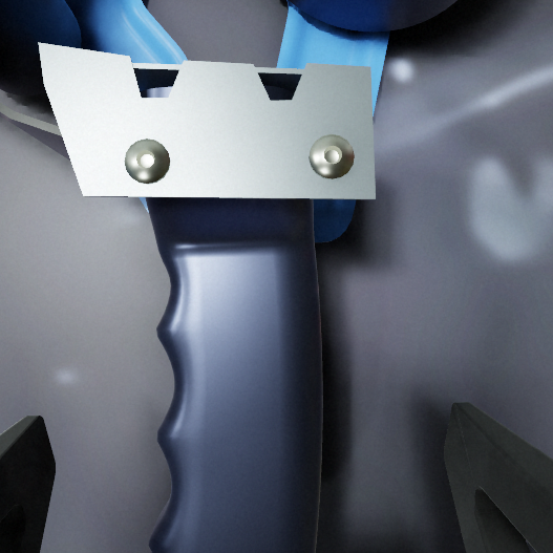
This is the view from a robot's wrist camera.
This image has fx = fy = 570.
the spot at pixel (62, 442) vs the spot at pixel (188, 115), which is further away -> The spot at pixel (62, 442).
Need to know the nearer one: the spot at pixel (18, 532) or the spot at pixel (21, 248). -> The spot at pixel (18, 532).
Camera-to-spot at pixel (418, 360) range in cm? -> 17.5 centimetres.
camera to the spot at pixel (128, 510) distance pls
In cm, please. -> 17.1 centimetres.
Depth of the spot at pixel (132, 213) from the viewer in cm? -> 17.3 centimetres.
